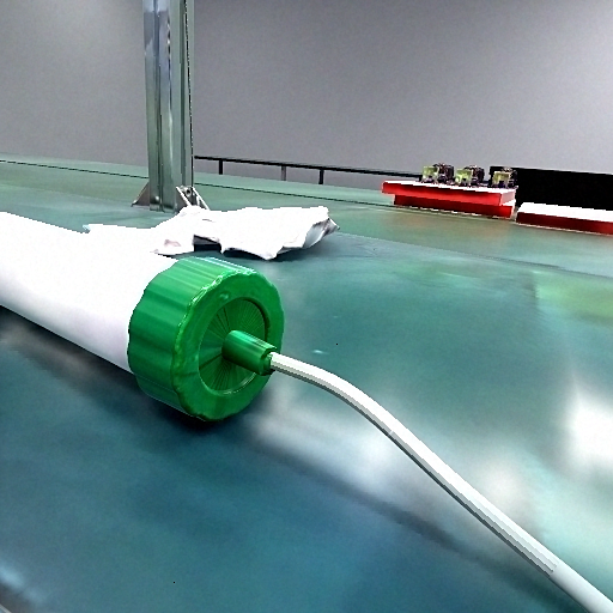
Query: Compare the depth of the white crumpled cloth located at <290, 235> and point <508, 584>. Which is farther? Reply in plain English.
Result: In terms of distance to the camera, between the white crumpled cloth located at <290, 235> and point <508, 584> the larger belongs to the white crumpled cloth located at <290, 235>.
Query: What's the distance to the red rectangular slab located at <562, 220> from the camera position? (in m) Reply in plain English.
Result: The camera's distance to the red rectangular slab located at <562, 220> comes out to 0.703 m.
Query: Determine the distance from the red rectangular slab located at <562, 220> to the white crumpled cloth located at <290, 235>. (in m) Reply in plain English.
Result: Taking depth into account, the red rectangular slab located at <562, 220> and the white crumpled cloth located at <290, 235> are 0.559 m apart.
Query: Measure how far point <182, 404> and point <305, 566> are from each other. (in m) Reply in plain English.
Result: A string stretched from point <182, 404> to point <305, 566> would measure 0.051 m.
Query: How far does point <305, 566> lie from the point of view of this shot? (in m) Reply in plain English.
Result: The camera sees point <305, 566> at a depth of 0.090 m.
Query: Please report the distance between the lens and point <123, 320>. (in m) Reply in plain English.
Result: The range from the camera to point <123, 320> is 0.127 m.
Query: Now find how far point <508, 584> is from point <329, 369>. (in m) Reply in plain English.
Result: As the crow flies, point <329, 369> to point <508, 584> is 0.097 m.
